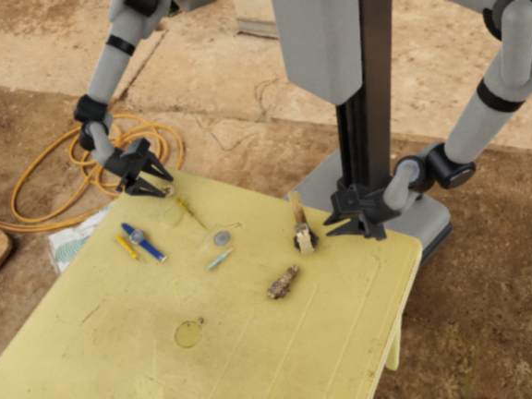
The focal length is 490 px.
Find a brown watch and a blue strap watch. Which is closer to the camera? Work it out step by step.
Brown watch: at (277, 289), depth ≈ 91.2 cm
Blue strap watch: at (140, 235), depth ≈ 105.4 cm
Comparison: 91.2 < 105.4
Answer: brown watch
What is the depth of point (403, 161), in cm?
82.8
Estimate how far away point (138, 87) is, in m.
2.431
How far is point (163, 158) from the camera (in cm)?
212.6
